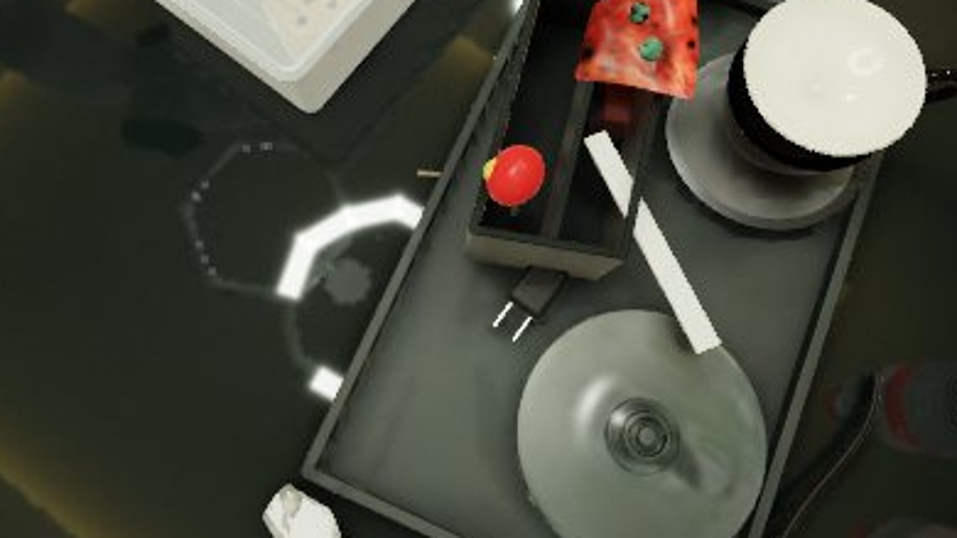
Set the gripper width for the black cup at pixel (837, 89): how wide is it?
Options: 0.06 meters | 0.09 meters
0.09 meters
Set the gripper width for the small red ball: how wide is it?
Options: 0.23 meters | 0.11 meters | 0.06 meters | 0.03 meters
0.03 meters
Looking at this photo, what's the depth of the red wrapped snack at pixel (666, 47)?
Options: 0.28 meters | 0.13 meters | 0.19 meters | 0.41 meters
0.41 meters
How far is the black cup at pixel (837, 89) from me, looking through this camera?
Options: 0.60 meters | 0.41 meters | 0.29 meters
0.41 meters
What's the z-distance of the small red ball from the camera?
Options: 0.19 meters | 1.50 meters | 0.76 meters | 0.38 meters
0.38 meters
